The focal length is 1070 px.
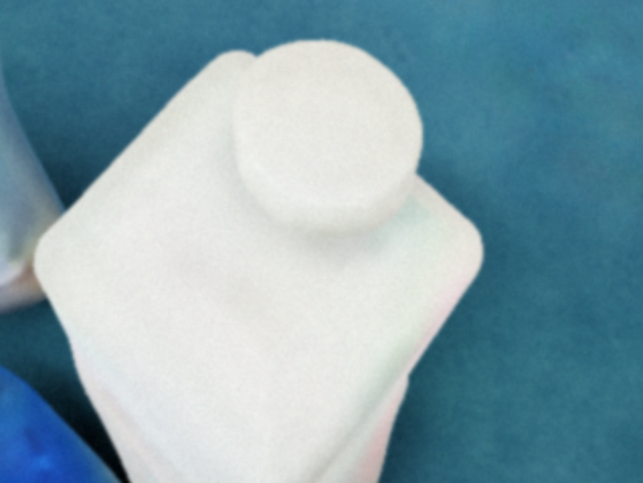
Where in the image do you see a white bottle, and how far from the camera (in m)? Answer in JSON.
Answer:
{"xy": [225, 451], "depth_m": 0.155}

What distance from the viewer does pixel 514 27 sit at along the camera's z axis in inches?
10.72

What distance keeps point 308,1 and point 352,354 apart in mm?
137

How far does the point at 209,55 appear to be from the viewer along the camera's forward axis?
263mm

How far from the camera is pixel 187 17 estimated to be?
0.266 m

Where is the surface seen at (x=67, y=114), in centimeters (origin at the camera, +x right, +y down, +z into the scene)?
(-6.1, -3.1, 25.5)

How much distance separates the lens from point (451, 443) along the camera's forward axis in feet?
0.780

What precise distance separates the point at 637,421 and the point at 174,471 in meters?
0.115

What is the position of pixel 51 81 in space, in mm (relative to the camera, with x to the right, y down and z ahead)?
(-66, -39, 257)

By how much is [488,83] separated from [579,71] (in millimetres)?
24

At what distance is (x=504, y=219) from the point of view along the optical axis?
255 millimetres

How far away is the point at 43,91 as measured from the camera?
256 mm

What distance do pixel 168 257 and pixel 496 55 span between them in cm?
14.3

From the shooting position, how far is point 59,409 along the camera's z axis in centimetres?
23.3

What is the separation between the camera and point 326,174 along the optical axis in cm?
14.4
